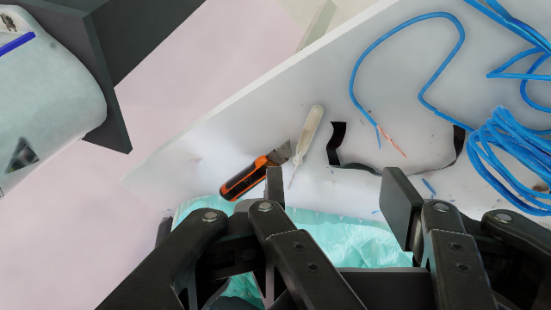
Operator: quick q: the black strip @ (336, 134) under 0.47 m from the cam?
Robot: yes
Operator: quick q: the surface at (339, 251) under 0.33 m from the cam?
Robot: no
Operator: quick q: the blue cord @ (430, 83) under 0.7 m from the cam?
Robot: yes
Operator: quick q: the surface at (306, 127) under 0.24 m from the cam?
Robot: no
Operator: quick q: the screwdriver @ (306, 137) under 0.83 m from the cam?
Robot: yes
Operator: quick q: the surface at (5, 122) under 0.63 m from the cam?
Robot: yes
